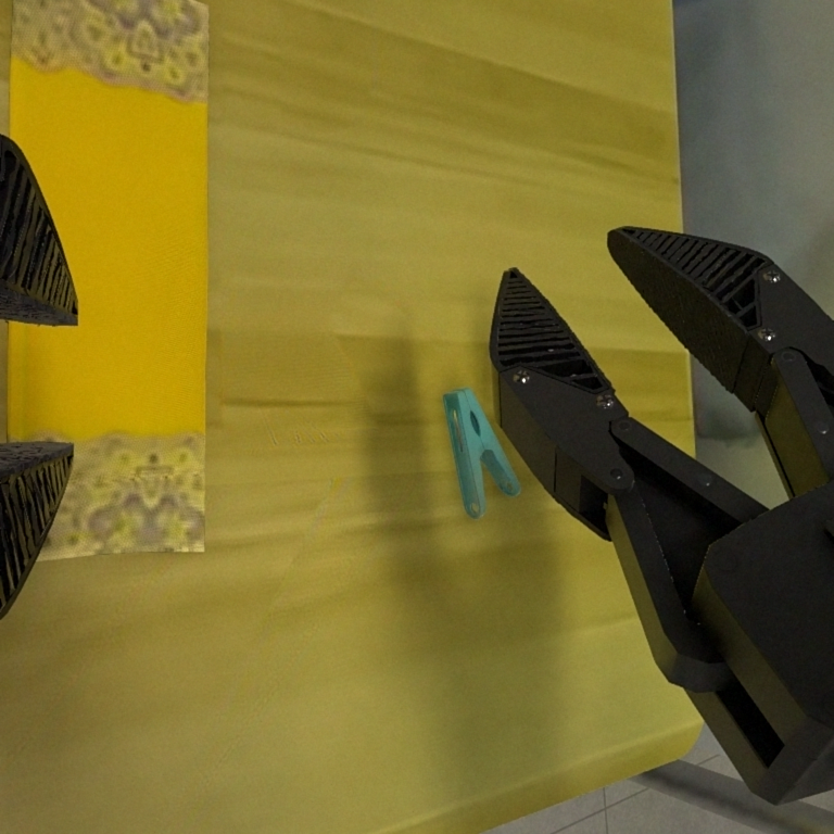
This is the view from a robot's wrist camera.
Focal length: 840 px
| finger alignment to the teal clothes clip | right: 9.2 centimetres, then down: 1.6 centimetres |
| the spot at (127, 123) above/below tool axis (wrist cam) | up: 9.6 centimetres |
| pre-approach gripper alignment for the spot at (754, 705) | right: 16.0 centimetres, then down: 7.5 centimetres |
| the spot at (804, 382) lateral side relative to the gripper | right |
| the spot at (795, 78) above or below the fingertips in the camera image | above |
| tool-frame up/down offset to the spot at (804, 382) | up: 0.1 centimetres |
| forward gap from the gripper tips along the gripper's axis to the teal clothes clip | 18.9 centimetres |
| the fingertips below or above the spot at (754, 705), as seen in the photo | above |
